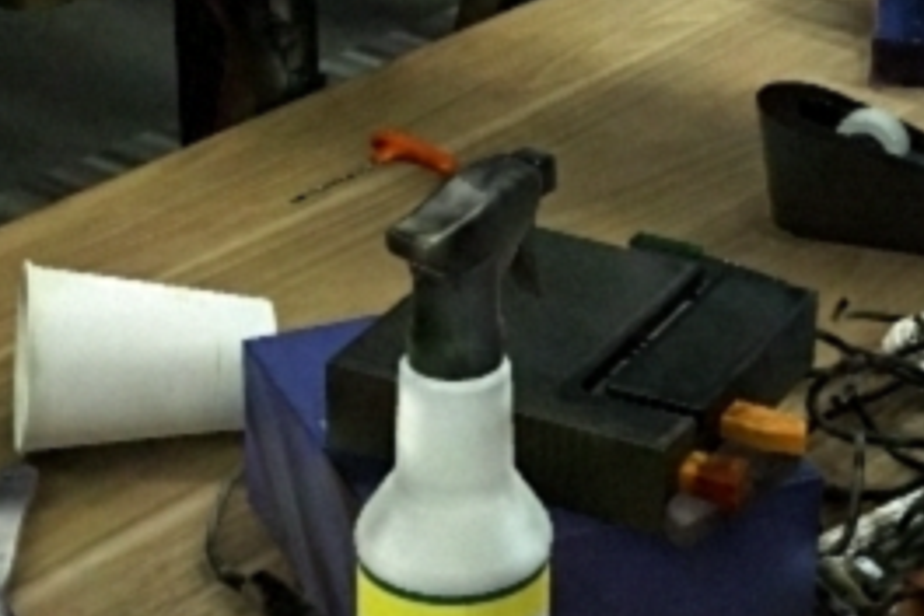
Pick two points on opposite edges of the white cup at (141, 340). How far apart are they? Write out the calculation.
Physical size ≈ 7.0 cm
Edge pixels: (128, 440), (150, 283)
Size in pixels = sqrt((150 - 128)^2 + (440 - 283)^2) = 159 px
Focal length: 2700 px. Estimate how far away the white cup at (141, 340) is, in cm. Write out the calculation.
Depth = focal length * physical size / size in pixels = 2700 * 7.0 / 159 = 118.9 cm
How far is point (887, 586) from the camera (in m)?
1.107
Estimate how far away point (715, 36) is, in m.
1.709
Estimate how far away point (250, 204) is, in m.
1.463
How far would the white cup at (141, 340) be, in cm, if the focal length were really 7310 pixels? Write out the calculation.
Depth = focal length * physical size / size in pixels = 7310 * 7.0 / 159 = 321.8 cm
